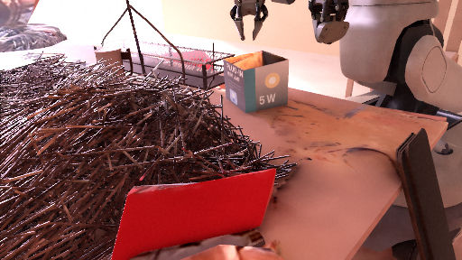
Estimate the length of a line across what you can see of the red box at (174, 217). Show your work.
Real span ~ 19.1 cm
Edges: (120, 224), (267, 205)
Span in the image = sqrt((267 - 120)**2 + (224 - 205)**2) = 148 px
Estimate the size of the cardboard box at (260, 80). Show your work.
Real span ~ 17.3 cm
Edges: (224, 84), (288, 78)
Span in the image = sqrt((288 - 224)**2 + (84 - 78)**2) = 64 px
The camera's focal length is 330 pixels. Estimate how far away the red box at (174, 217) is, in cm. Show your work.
Depth = focal length * real span / span in the image = 330 * 19.1 / 148 = 42.6 cm
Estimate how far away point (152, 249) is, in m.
0.383
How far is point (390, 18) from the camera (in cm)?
80.1
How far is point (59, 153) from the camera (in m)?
0.434
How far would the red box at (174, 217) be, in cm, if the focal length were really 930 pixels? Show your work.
Depth = focal length * real span / span in the image = 930 * 19.1 / 148 = 120.0 cm
